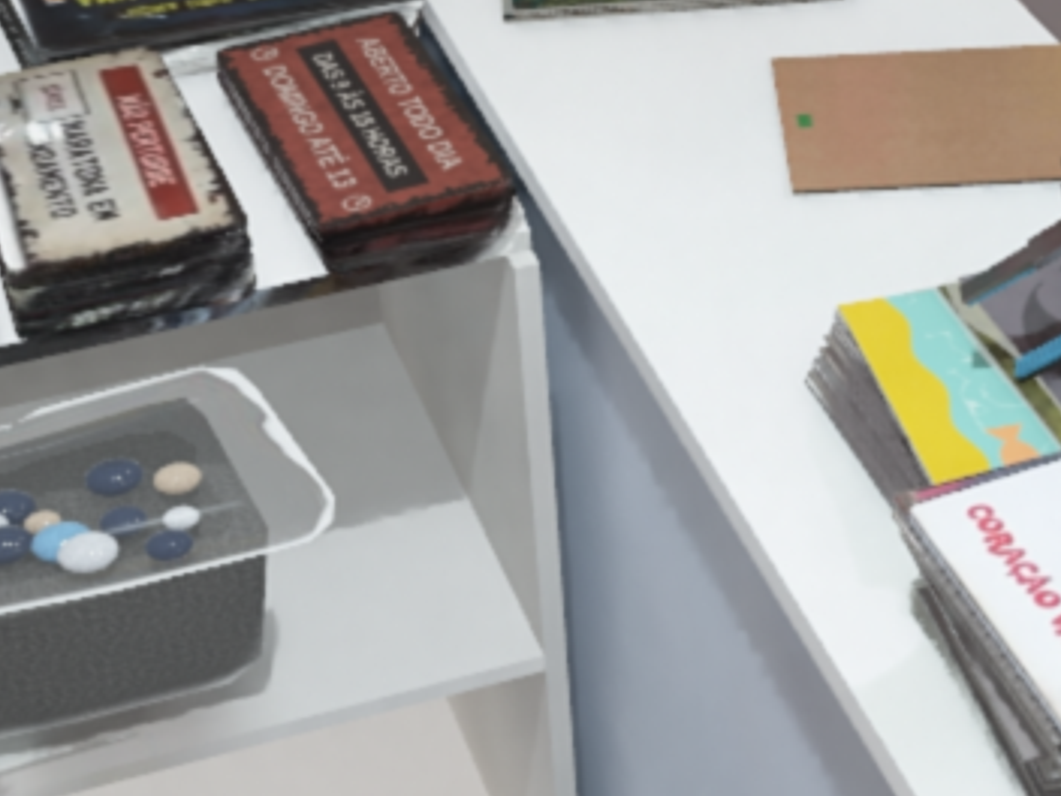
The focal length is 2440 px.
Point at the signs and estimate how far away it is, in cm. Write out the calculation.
Location: (161, 263)
Edges: (6, 284), (252, 257)
Size in the image = sqrt((252 - 6)**2 + (284 - 257)**2) = 247 px
True size ~ 17.9 cm
Depth = focal length * true size / size in the image = 2440 * 17.9 / 247 = 176.8 cm
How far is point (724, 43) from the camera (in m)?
2.015
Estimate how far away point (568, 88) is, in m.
1.970
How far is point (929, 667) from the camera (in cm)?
145.3
